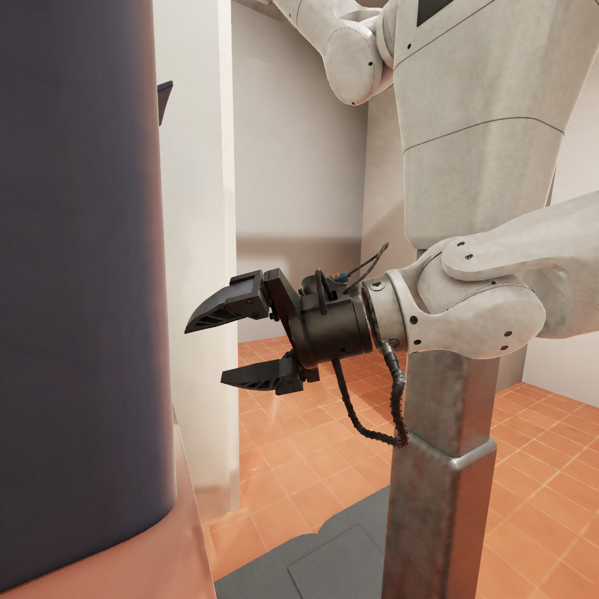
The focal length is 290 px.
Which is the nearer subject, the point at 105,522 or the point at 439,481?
the point at 105,522

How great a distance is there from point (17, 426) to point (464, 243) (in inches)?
11.74

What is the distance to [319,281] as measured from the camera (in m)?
0.252

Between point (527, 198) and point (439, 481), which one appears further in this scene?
point (439, 481)

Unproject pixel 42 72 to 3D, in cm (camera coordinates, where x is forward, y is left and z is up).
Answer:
(9.9, 8.7, 7.7)

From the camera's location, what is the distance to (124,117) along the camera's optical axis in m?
0.114

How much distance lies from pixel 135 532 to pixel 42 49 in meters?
0.209

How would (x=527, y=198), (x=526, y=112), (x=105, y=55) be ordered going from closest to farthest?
(x=105, y=55)
(x=526, y=112)
(x=527, y=198)

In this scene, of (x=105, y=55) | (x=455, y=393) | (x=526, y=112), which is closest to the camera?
(x=105, y=55)

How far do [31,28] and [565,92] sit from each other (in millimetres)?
471

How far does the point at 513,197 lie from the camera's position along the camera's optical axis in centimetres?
33.6

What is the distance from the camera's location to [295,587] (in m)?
0.761

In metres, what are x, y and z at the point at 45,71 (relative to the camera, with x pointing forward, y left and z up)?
(0.099, 0.086, 0.077)

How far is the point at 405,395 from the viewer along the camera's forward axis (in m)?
0.488

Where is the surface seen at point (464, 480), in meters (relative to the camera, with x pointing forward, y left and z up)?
(0.422, -0.238, -0.261)

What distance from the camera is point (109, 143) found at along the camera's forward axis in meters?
0.112

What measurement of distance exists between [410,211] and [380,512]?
3.326ft

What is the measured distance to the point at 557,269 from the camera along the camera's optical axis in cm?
21.6

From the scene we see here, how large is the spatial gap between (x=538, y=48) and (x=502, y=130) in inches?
2.87

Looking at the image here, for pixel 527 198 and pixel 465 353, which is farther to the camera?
pixel 527 198

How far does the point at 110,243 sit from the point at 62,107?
0.048 m

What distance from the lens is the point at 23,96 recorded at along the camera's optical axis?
98 mm

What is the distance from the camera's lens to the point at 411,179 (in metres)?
0.417
